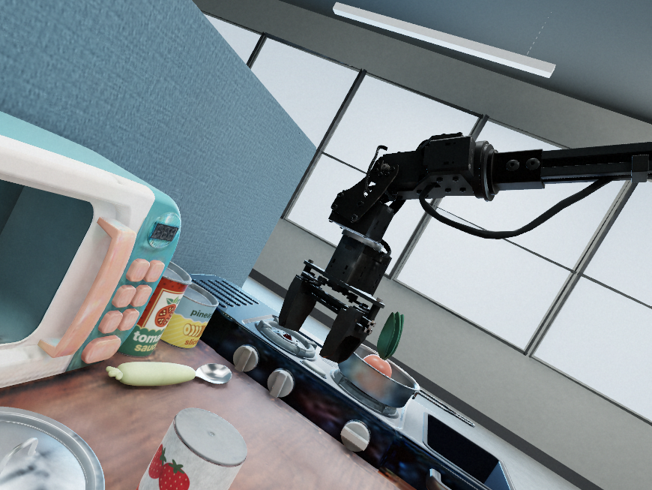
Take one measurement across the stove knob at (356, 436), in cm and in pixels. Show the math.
Actual size: about 2.7 cm
Opposite edges: (342, 430), (367, 442)
Apparent size = sqrt((367 - 342)^2 + (442 - 430)^2) = 28 px
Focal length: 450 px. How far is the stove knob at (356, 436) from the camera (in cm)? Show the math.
Distance = focal length * actual size / apparent size = 450 * 2.7 / 28 = 43.4 cm
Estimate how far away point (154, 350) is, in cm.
45.1
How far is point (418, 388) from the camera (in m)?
0.505
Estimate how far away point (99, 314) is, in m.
0.305
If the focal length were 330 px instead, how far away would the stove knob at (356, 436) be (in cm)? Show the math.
Distance = focal length * actual size / apparent size = 330 * 2.7 / 28 = 31.8 cm
